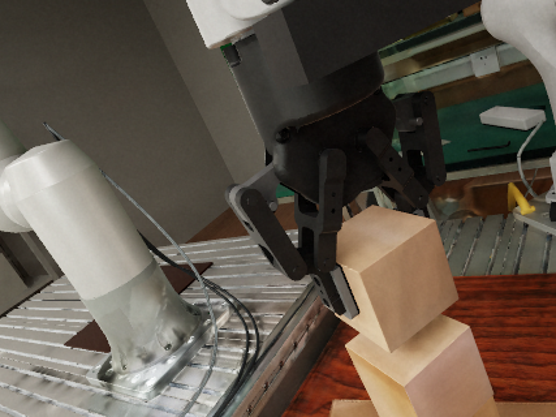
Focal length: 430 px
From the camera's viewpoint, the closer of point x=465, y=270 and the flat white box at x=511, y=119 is point x=465, y=270.
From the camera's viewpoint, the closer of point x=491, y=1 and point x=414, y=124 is point x=414, y=124.
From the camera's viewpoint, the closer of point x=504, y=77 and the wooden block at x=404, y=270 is the wooden block at x=404, y=270.
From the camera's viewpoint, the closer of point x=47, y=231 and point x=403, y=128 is point x=403, y=128.
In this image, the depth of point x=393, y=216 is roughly 27.2 centimeters.
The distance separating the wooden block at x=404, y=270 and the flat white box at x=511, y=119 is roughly 115.4 centimeters.
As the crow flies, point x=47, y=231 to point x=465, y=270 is 67.3 centimeters.
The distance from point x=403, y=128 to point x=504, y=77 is 155.7 centimeters.
